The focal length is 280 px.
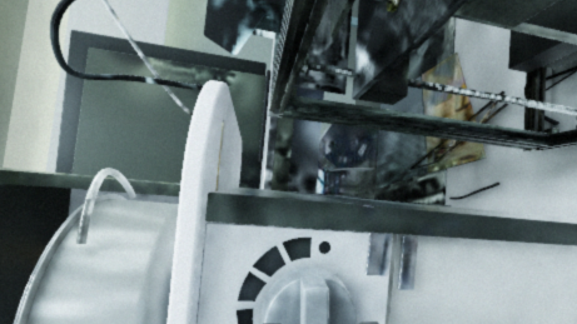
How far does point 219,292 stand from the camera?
0.12m

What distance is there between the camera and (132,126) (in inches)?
25.76

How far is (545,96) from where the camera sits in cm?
45.9

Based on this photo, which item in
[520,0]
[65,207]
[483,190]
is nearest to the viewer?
[520,0]

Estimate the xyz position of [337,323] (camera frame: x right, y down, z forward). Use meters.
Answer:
(0.022, 0.071, 0.117)

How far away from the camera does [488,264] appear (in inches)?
5.66

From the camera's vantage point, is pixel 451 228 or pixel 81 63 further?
pixel 81 63

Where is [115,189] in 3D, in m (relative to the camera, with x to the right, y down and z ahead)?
(-0.171, 0.029, 0.294)

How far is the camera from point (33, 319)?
112 mm

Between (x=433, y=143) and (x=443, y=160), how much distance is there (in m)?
0.07

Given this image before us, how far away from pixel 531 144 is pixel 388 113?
260 mm

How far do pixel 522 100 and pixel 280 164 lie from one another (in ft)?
1.11

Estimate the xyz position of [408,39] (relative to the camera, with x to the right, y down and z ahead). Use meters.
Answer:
(0.093, -0.092, 0.217)

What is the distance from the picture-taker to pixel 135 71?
67.0cm

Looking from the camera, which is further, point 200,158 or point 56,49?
point 56,49

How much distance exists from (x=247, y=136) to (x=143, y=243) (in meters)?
0.56

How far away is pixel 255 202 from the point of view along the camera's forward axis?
0.12 meters

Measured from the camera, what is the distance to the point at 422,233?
5.16 inches

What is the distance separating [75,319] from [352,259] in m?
0.12

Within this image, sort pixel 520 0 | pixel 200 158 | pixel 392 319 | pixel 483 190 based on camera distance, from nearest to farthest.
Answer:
pixel 200 158
pixel 392 319
pixel 520 0
pixel 483 190

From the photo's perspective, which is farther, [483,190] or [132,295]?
[483,190]

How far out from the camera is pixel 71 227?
0.447ft

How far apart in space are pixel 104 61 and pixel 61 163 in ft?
0.79
